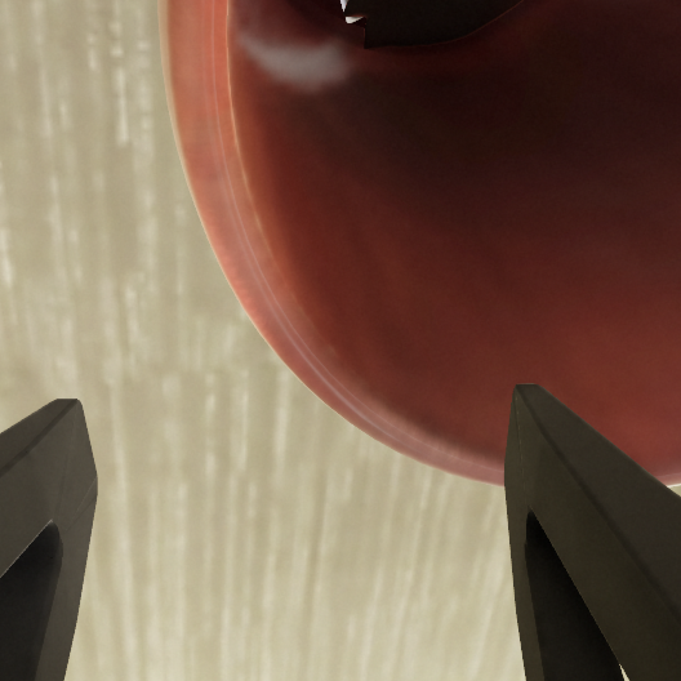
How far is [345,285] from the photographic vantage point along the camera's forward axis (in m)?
0.293

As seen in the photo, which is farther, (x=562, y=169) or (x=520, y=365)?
(x=562, y=169)

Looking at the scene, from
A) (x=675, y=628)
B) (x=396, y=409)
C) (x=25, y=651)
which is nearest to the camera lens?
(x=675, y=628)

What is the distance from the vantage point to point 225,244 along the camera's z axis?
21.9 centimetres

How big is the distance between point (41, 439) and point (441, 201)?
0.319m

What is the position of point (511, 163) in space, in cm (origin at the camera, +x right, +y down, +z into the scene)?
(7.7, -8.0, 43.3)

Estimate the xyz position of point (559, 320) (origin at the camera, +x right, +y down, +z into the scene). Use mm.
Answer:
(82, -7, 357)

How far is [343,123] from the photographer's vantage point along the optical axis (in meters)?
0.409

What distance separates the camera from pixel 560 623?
9.5 cm

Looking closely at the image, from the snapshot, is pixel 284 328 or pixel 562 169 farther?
pixel 562 169

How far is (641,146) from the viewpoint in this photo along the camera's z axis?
42.0 cm

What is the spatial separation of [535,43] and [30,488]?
0.449 metres

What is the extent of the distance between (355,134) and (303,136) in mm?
59

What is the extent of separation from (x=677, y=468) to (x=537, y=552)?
22.9 cm

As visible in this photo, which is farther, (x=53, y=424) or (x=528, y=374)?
(x=528, y=374)

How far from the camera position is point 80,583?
11.0cm

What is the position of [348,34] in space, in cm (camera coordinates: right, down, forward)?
(0.4, -15.8, 49.6)

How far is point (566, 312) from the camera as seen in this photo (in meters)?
0.361

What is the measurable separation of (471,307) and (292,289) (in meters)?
0.123

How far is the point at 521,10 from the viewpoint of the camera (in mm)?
508

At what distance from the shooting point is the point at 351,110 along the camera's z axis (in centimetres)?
42.7

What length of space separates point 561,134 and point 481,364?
168 millimetres

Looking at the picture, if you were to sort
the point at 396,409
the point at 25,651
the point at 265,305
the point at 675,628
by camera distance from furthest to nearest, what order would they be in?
the point at 396,409 > the point at 265,305 > the point at 25,651 > the point at 675,628
